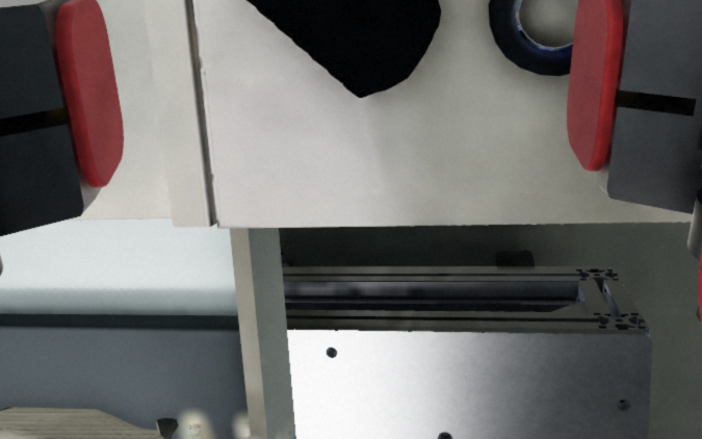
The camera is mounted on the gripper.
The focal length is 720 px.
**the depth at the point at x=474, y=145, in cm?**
22.0 centimeters or so.

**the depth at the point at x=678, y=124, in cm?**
12.1 centimeters or so.

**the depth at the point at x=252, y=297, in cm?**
36.6 centimeters or so.

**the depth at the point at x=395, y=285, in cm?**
72.4 centimeters or so.

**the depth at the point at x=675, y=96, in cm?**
12.0 centimeters or so.

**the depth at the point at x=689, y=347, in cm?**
96.0 centimeters or so.

